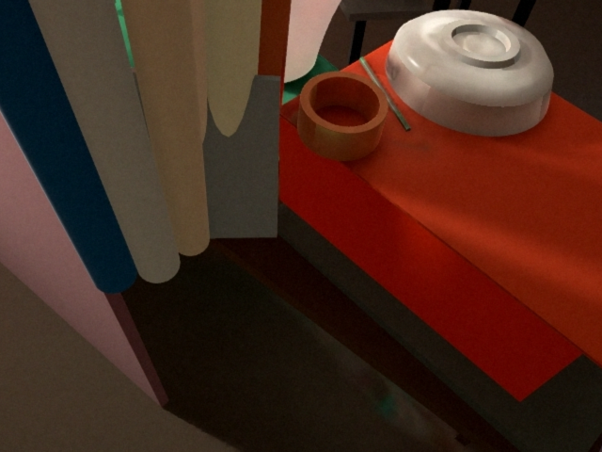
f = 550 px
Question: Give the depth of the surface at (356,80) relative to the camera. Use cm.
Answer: 62.1

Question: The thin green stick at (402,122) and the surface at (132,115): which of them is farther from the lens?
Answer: thin green stick at (402,122)

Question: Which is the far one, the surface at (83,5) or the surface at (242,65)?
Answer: surface at (242,65)

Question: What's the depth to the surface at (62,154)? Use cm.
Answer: 53.2

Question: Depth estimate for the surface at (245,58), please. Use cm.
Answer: 57.1

